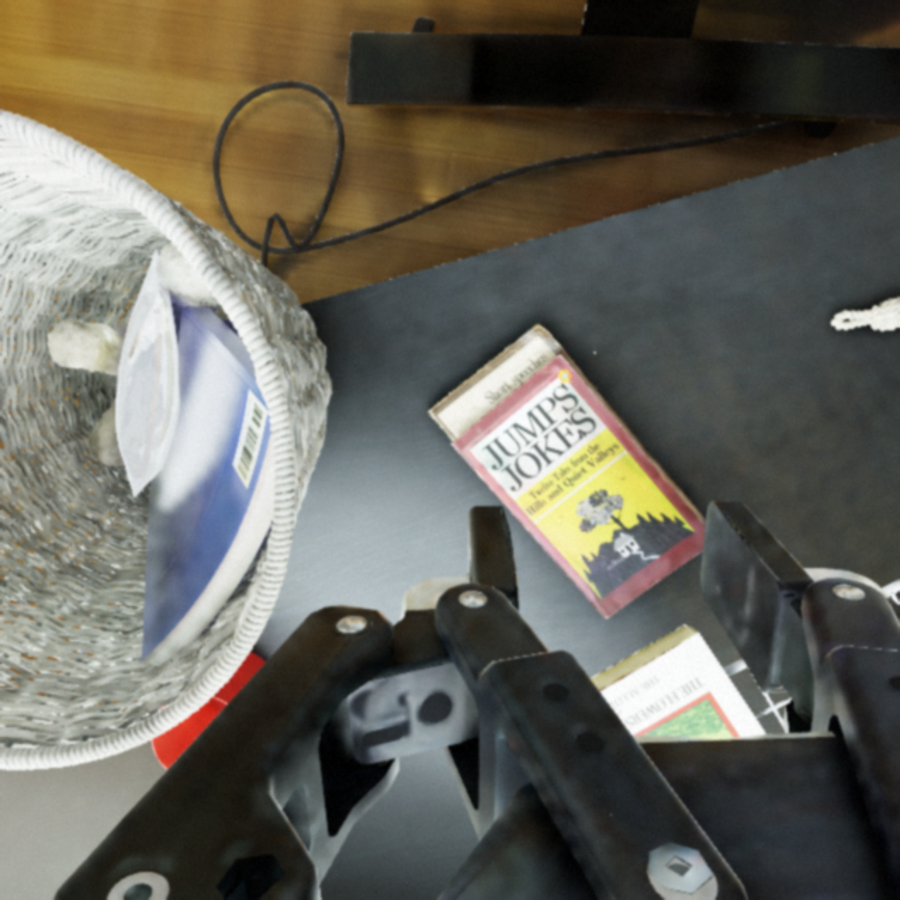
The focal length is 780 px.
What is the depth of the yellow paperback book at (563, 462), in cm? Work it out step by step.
True size ≈ 17.7 cm
Edges: (507, 396), (662, 579)
Apparent size = √((662 - 507)² + (579 - 396)²) = 240 px
Distance = focal length · true size / apparent size = 780 · 17.7 / 240 = 57.5 cm
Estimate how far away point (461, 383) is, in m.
0.582
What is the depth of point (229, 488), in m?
0.401
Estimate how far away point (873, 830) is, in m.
0.078
